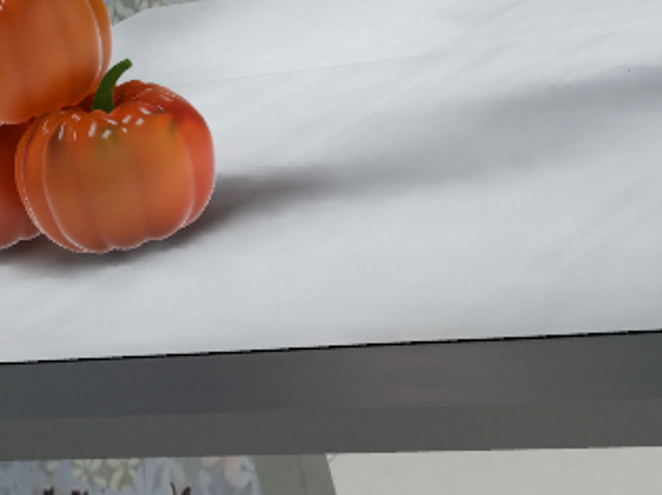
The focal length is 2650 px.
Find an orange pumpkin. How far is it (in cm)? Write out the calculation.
Position in the image: (81, 186)
Edges: (33, 222), (199, 113)
Size in the image = √((199 − 33)² + (222 − 113)²) = 199 px
Physical size ≈ 8.5 cm
Depth = focal length × physical size ÷ size in the image = 2650 × 8.5 ÷ 199 = 113.2 cm
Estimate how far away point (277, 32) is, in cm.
154.6
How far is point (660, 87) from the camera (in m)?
1.168
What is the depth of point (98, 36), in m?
1.154
